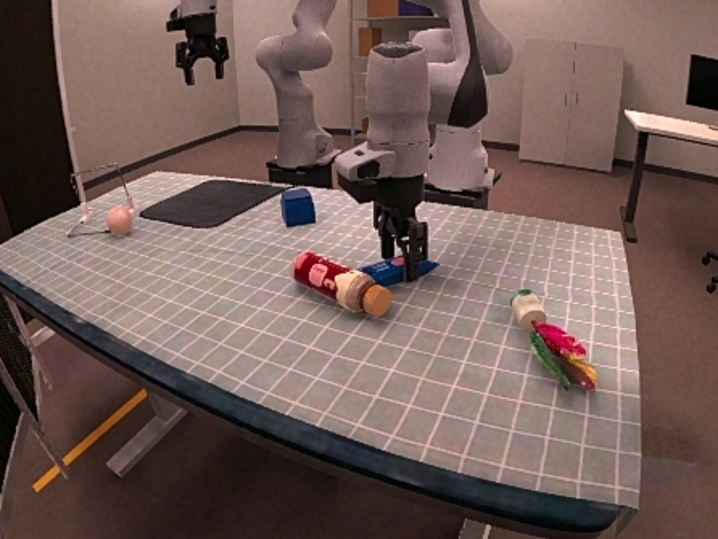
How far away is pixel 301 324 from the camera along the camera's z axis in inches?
24.33

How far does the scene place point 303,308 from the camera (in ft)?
2.145

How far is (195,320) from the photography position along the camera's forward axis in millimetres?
632

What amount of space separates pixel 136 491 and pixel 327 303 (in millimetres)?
1010

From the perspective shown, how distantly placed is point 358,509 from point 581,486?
0.906 m

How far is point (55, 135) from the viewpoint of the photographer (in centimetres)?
139.4

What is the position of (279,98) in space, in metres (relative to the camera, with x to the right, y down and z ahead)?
(-0.235, -0.484, 1.211)

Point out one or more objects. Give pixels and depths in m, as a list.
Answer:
- coffee bottle (342, 283): 0.621 m
- colourful feather shuttlecock (527, 301): 0.570 m
- blue toy block (295, 211): 0.904 m

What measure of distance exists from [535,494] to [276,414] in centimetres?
28.1

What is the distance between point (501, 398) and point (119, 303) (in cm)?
59.9

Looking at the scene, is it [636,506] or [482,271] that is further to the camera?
[482,271]

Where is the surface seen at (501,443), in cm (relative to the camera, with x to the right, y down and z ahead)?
(14.0, 17.7, 41.5)

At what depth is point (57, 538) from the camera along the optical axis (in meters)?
0.950

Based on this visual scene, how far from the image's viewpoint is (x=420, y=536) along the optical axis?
1019mm

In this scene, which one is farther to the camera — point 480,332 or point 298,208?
point 298,208

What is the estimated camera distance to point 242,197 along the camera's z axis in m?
1.097

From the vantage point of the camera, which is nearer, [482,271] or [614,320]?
[614,320]

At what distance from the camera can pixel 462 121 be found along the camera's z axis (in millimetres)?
621
